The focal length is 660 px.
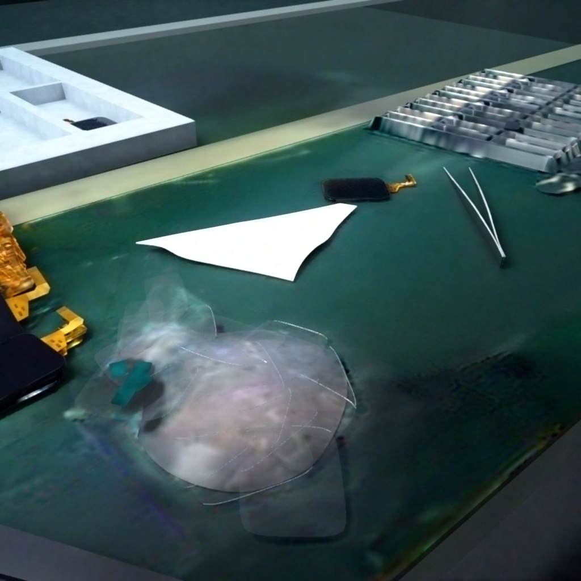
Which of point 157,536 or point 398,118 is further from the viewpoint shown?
point 398,118

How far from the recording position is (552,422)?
25.4 centimetres

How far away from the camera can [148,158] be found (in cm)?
51.0

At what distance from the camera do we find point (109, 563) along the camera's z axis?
0.563 feet

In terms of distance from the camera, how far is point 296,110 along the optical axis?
0.619 m

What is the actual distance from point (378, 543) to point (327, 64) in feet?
2.176

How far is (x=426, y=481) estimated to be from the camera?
229 millimetres

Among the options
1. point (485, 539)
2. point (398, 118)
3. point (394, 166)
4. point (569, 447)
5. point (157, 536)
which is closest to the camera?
point (157, 536)

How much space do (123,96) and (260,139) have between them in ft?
0.472

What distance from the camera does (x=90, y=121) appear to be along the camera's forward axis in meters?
0.555

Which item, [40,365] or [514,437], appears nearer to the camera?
[514,437]

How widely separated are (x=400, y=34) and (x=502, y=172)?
527mm

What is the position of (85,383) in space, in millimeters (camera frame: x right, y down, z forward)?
(-85, 39, 273)

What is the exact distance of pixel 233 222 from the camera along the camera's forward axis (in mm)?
401

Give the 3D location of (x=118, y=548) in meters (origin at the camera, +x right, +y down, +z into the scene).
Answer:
(-0.054, 0.081, 0.206)

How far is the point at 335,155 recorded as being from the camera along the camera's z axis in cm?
49.7

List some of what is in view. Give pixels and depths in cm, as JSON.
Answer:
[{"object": "black screen", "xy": [30, 362], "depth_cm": 27.4}, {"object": "blister tray", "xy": [541, 110], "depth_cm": 55.9}, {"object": "flat white sheet", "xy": [308, 229], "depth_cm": 38.6}, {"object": "tweezers", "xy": [492, 244], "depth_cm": 36.7}]

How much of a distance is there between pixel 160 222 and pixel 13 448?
0.189 m
